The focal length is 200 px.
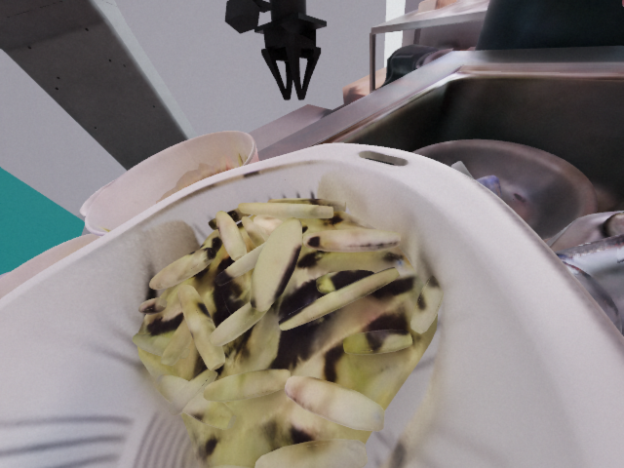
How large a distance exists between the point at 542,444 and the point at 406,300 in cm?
5.5

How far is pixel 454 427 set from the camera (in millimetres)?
74

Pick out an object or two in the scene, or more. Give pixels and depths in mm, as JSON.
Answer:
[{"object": "vegetable stick", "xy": [234, 250], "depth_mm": 121}]

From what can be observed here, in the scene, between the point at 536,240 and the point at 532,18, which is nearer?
the point at 536,240

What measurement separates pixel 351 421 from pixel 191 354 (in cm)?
10.5

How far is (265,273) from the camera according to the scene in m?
0.105

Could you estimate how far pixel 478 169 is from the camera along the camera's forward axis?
19.04 inches

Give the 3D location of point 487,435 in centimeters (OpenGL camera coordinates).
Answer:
(5.3, -6.1, -6.0)

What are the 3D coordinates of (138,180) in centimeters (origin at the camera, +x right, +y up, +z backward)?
(-21.7, 6.7, -25.1)

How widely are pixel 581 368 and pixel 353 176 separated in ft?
0.356

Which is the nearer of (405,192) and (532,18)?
(405,192)

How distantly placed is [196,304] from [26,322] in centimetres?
9.6

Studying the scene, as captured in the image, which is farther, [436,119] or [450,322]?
[436,119]

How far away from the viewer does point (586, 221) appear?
0.596 ft

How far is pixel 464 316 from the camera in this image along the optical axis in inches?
3.01

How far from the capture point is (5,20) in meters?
0.324

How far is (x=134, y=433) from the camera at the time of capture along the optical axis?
0.429 ft

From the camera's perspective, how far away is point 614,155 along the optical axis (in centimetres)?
36.0
